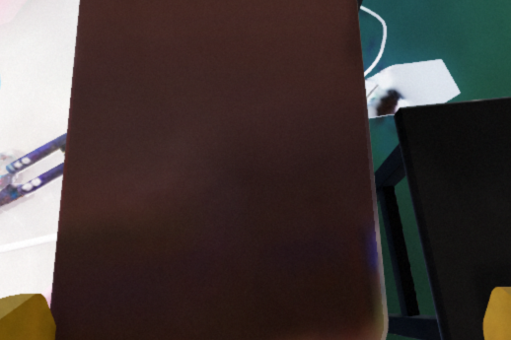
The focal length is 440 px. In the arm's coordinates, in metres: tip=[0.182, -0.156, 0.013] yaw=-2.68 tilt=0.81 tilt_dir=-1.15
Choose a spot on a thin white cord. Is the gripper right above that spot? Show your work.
Thin white cord: pixel (54, 236)
Going straight down, the gripper lands at: (272, 303)
Gap right in the picture ~ -0.125 m
Gap up in the picture ~ 0.042 m
Picture right, in the arm's axes = (cos(yaw), sin(yaw)) = (cos(-2.68), sin(-2.68)) = (-0.895, -0.445)
Picture up, in the arm's axes = (-sin(yaw), cos(yaw)) = (0.445, -0.895)
Move = gap right * picture right + gap up * picture up = -0.125 * (-0.895, -0.445) + 0.042 * (0.445, -0.895) = (0.131, 0.018) m
Target = tip + move = (0.182, -0.156) + (0.131, 0.018) = (0.313, -0.138) m
Length of the move = sqrt(0.131**2 + 0.018**2) = 0.132 m
Lined up (within 0.02 m)? 0.132 >= 0.02, so no
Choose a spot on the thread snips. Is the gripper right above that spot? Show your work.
Thread snips: pixel (38, 182)
Going straight down, the gripper lands at: (272, 303)
Gap right in the picture ~ -0.137 m
Gap up in the picture ~ 0.074 m
Picture right, in the arm's axes = (cos(yaw), sin(yaw)) = (cos(-2.68), sin(-2.68)) = (-0.895, -0.445)
Picture up, in the arm's axes = (-sin(yaw), cos(yaw)) = (0.445, -0.895)
Move = gap right * picture right + gap up * picture up = -0.137 * (-0.895, -0.445) + 0.074 * (0.445, -0.895) = (0.156, -0.005) m
Target = tip + move = (0.182, -0.156) + (0.156, -0.005) = (0.338, -0.161) m
Length of the move = sqrt(0.156**2 + (-0.005)**2) = 0.156 m
Lined up (within 0.02 m)? 0.156 >= 0.02, so no
